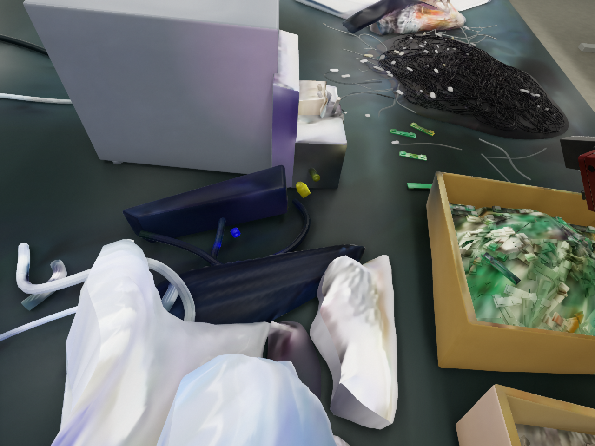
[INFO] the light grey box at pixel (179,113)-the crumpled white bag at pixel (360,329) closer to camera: crumpled white bag
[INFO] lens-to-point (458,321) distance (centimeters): 29.3
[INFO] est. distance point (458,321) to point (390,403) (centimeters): 8.8
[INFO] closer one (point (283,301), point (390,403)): point (390,403)
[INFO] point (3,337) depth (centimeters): 29.1
